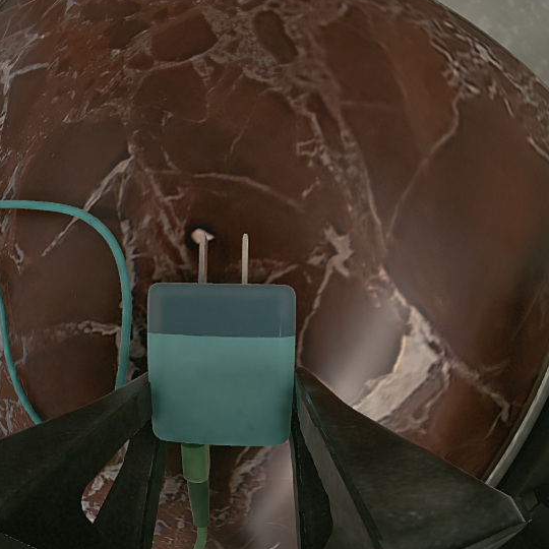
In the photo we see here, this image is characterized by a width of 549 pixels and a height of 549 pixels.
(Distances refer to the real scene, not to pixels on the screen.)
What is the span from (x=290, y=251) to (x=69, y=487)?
9.8cm

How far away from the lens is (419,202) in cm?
11.6

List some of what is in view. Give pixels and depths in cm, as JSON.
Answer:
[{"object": "smaller teal plug", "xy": [245, 354], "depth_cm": 7.8}]

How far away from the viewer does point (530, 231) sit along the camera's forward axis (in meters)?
0.119

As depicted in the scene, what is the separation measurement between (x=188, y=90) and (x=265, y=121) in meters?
0.037

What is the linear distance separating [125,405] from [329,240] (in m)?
0.087

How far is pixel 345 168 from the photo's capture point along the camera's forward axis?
11.5 cm

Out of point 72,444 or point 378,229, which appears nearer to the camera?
point 72,444

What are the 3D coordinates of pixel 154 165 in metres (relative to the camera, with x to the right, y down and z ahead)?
(-0.047, -0.044, 0.112)

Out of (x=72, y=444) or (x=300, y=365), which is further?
(x=300, y=365)

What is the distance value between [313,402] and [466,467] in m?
0.121

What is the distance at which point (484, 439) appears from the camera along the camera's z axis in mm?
115

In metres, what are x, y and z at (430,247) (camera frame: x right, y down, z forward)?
(0.064, -0.011, 0.116)

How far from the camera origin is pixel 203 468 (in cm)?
8.1

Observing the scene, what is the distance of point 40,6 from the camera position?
0.368ft

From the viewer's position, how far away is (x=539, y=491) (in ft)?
0.301

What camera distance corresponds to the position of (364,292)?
0.374 ft

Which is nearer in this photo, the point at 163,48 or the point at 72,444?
the point at 72,444
